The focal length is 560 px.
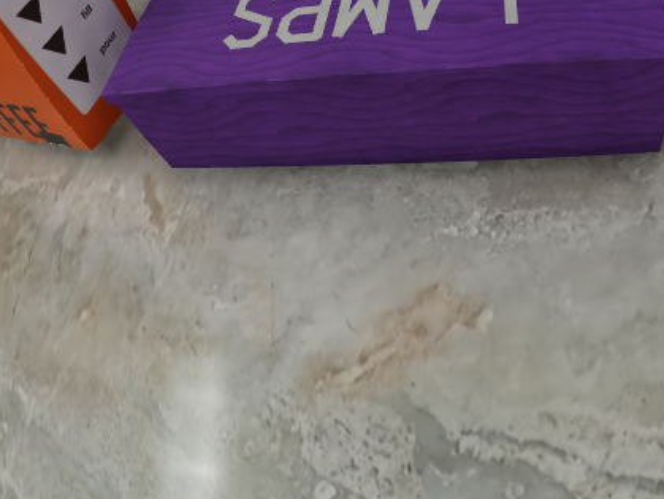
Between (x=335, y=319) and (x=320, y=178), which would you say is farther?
(x=320, y=178)

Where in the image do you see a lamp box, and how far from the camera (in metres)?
[355,114], 0.161 metres

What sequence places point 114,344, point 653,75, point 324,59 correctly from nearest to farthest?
point 653,75 < point 324,59 < point 114,344

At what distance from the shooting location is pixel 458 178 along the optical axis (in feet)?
0.571

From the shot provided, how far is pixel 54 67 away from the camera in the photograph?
19.1 cm

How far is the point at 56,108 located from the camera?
199mm

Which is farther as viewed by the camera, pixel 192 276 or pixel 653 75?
pixel 192 276

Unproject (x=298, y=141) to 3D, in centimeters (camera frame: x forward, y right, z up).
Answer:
(17.9, -1.1, 3.4)

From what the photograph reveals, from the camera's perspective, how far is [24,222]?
0.229 m

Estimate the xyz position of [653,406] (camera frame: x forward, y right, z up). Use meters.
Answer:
(0.127, 0.080, -0.046)

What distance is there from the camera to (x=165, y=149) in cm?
20.0

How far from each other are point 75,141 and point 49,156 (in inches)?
1.32

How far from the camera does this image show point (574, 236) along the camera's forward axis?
15.4cm

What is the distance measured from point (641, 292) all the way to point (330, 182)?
0.105m

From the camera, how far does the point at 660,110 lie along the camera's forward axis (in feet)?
0.442

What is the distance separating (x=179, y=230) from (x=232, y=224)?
21 millimetres

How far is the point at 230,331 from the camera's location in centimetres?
17.7

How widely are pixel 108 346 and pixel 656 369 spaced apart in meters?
0.172
